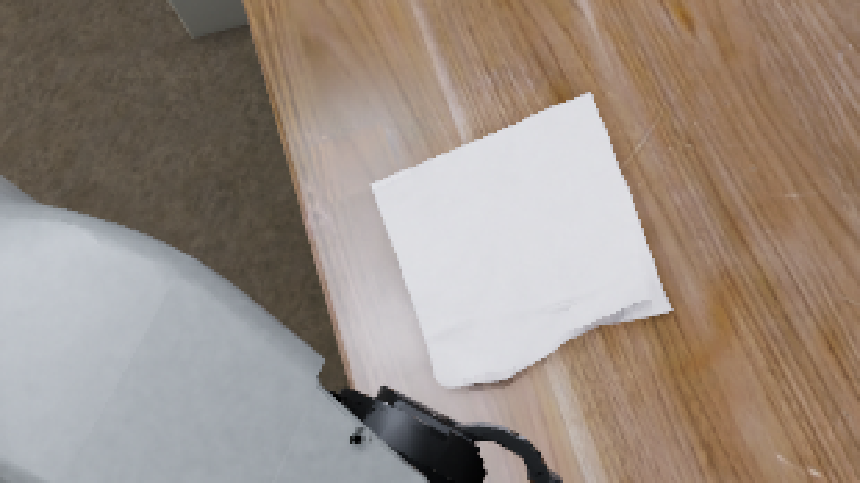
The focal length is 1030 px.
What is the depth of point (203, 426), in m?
0.338
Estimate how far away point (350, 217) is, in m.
0.636
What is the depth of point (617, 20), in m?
0.681
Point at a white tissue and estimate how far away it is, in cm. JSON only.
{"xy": [473, 259], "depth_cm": 60.9}
